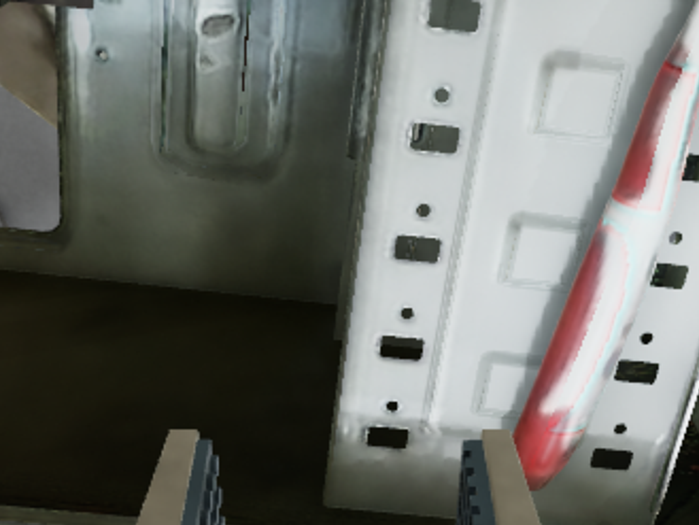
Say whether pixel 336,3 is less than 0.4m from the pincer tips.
Yes
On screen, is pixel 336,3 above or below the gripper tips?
Above
